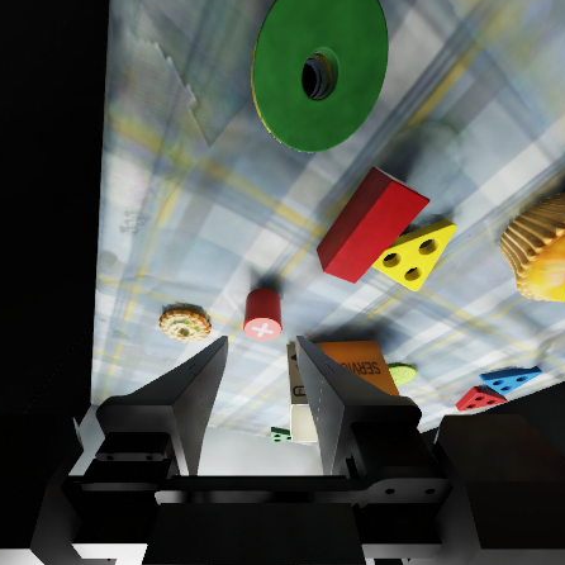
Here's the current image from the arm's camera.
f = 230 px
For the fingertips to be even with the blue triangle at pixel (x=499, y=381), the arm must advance 6.3 centimetres.
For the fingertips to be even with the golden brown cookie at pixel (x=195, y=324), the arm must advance 3.5 centimetres.
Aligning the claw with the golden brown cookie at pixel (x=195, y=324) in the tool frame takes 5.7 centimetres left and 1.4 centimetres down.
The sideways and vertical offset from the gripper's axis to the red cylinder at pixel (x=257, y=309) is 0.3 centimetres left and 1.7 centimetres up.
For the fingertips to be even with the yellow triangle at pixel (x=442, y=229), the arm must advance 1.1 centimetres.
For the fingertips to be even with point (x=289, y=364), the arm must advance 3.2 centimetres.
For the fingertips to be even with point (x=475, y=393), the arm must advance 6.8 centimetres.
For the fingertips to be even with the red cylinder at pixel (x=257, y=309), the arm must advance 1.1 centimetres.
